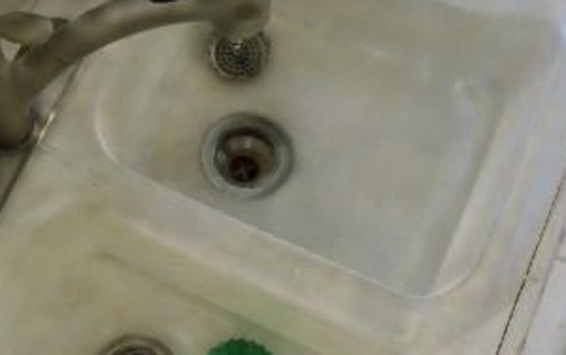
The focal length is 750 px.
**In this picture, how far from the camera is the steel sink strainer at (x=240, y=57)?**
The photo places the steel sink strainer at (x=240, y=57) at a depth of 982 millimeters.

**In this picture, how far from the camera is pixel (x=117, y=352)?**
The photo places pixel (x=117, y=352) at a depth of 867 millimeters.

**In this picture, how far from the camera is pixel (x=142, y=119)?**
The photo places pixel (x=142, y=119) at a depth of 928 millimeters.

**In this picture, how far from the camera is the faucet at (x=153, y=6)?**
The photo places the faucet at (x=153, y=6) at a depth of 556 millimeters.

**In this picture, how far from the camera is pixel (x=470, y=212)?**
The photo places pixel (x=470, y=212) at a depth of 887 millimeters.

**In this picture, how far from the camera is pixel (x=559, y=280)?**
The photo places pixel (x=559, y=280) at a depth of 741 millimeters.

